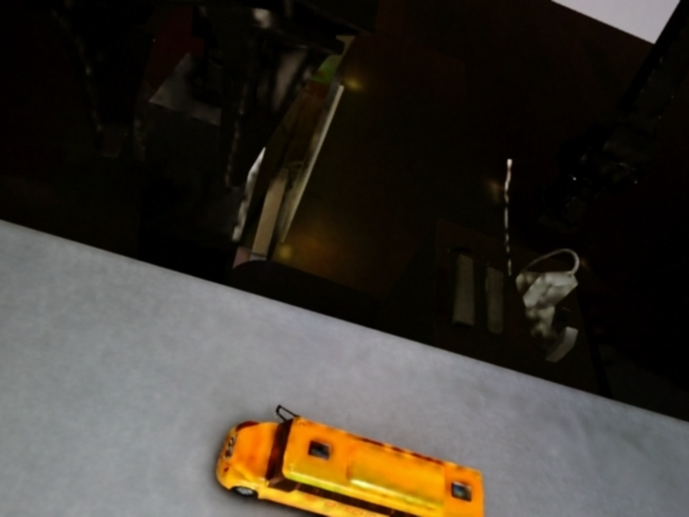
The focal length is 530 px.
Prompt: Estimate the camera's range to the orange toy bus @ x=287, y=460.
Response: 36.3 cm

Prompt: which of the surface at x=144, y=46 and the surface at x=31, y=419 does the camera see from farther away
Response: the surface at x=31, y=419

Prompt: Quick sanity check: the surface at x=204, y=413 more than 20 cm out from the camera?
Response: yes

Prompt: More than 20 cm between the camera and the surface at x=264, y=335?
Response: yes

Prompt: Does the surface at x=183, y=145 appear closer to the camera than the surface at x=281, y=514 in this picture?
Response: no

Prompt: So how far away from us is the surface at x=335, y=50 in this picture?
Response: 22.9 cm

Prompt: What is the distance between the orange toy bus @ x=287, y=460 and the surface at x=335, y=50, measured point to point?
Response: 26.6 cm

